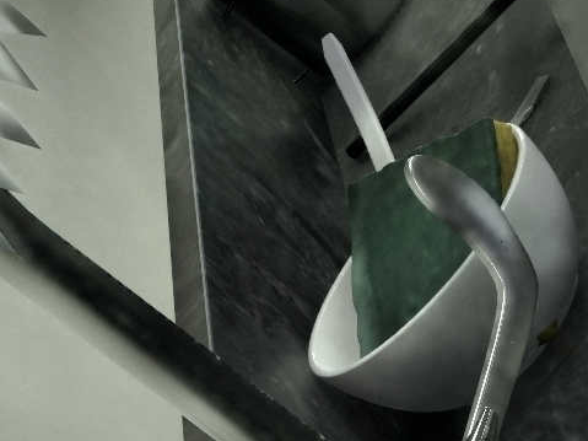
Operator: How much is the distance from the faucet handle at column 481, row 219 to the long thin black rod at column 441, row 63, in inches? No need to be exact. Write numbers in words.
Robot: seventeen inches
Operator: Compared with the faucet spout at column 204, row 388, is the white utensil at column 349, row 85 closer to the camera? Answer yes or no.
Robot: no
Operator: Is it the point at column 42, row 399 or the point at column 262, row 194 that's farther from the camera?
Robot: the point at column 262, row 194
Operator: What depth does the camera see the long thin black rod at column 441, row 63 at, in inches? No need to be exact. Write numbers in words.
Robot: fifty-one inches
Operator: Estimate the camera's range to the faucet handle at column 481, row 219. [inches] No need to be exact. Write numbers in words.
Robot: thirty-five inches
